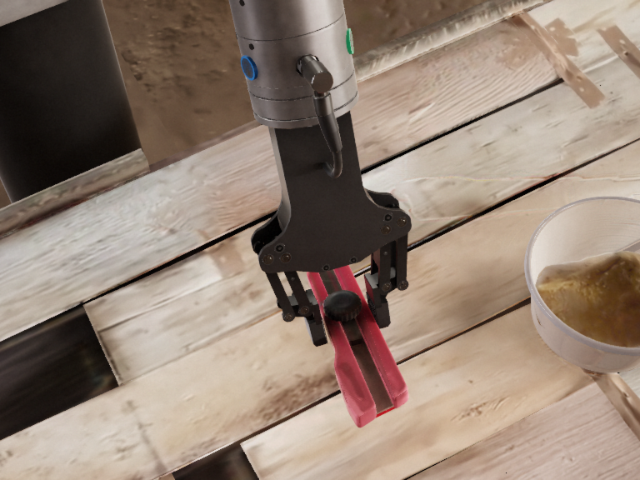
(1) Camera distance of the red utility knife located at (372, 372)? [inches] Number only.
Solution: 24.3
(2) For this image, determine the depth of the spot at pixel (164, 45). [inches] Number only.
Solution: 80.9
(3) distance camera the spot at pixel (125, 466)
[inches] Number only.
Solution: 26.5
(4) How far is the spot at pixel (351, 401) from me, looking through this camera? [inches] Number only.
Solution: 23.4
